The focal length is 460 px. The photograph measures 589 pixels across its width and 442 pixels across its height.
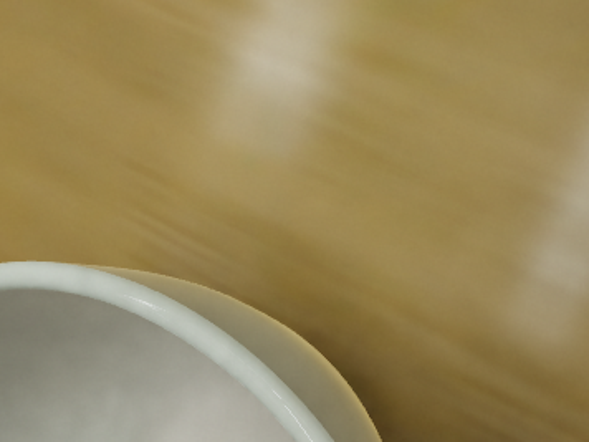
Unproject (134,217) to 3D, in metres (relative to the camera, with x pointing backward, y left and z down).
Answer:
(-0.189, 0.057, 0.000)

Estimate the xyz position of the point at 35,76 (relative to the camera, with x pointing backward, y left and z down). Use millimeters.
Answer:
(-208, 97, -55)

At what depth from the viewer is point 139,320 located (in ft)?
0.430

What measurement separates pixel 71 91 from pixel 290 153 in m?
0.095

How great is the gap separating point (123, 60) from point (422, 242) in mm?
130

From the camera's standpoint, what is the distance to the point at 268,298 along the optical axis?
6.50 inches

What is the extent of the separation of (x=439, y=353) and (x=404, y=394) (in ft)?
0.061

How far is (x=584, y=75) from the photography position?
12.3cm

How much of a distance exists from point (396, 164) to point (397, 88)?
2.4 centimetres

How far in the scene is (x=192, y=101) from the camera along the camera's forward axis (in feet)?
0.584

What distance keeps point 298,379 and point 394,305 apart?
8.1cm

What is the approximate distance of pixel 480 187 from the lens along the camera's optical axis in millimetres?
135

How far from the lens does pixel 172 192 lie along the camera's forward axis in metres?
0.182

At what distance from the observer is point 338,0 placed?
155 mm

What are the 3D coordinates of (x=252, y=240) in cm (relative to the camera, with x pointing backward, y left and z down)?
(-16.8, 1.3, 0.8)

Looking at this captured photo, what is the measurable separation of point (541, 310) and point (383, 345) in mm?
52

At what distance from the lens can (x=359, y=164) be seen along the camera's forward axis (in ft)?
0.496

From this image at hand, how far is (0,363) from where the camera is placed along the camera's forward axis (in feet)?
0.409
